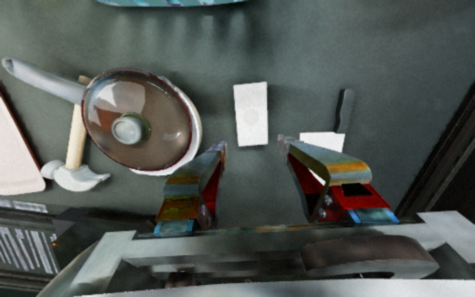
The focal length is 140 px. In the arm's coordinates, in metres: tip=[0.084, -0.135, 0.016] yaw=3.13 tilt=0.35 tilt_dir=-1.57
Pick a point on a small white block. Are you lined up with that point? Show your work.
Small white block: at (256, 134)
Spot straight below the gripper: (250, 135)
Offset right in the picture ≈ 0.008 m
Offset up in the picture ≈ 0.001 m
Picture right, in the arm's axes = (cos(yaw), sin(yaw)) = (cos(3.13), sin(3.13)) = (-1.000, 0.012)
Picture up, in the arm's axes = (-sin(yaw), cos(yaw)) = (-0.012, -1.000)
Move = offset right · picture right + offset up · picture up = 0.008 · (-1.000, 0.012) + 0.001 · (-0.012, -1.000) = (-0.008, -0.001) m
Target = tip + move = (0.084, -0.135) + (-0.008, -0.001) = (0.076, -0.136) m
Length of the move = √((-0.008)² + (-0.001)²) = 0.008 m
Lined up (within 0.02 m)? 0.008 < 0.02, so yes
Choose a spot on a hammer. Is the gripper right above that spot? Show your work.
Hammer: at (75, 174)
Spot straight below the gripper: (250, 135)
Offset right in the picture ≈ -0.245 m
Offset up in the picture ≈ -0.034 m
Picture right, in the arm's axes = (cos(yaw), sin(yaw)) = (cos(3.13), sin(3.13)) = (-1.000, 0.012)
Picture up, in the arm's axes = (-sin(yaw), cos(yaw)) = (-0.012, -1.000)
Move = offset right · picture right + offset up · picture up = -0.245 · (-1.000, 0.012) + (-0.034) · (-0.012, -1.000) = (0.245, 0.031) m
Target = tip + move = (0.084, -0.135) + (0.245, 0.031) = (0.329, -0.104) m
Length of the move = √(0.245² + 0.031²) = 0.247 m
Lined up (within 0.02 m)? 0.247 ≥ 0.02, so no
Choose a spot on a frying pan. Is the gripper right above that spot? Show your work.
Frying pan: at (41, 80)
Spot straight below the gripper: (250, 135)
Offset right in the picture ≈ -0.208 m
Offset up in the picture ≈ 0.080 m
Picture right, in the arm's axes = (cos(yaw), sin(yaw)) = (cos(3.13), sin(3.13)) = (-1.000, 0.012)
Picture up, in the arm's axes = (-sin(yaw), cos(yaw)) = (-0.012, -1.000)
Move = offset right · picture right + offset up · picture up = -0.208 · (-1.000, 0.012) + 0.080 · (-0.012, -1.000) = (0.207, -0.082) m
Target = tip + move = (0.084, -0.135) + (0.207, -0.082) = (0.291, -0.217) m
Length of the move = √(0.207² + (-0.082)²) = 0.223 m
Lined up (within 0.02 m)? 0.223 ≥ 0.02, so no
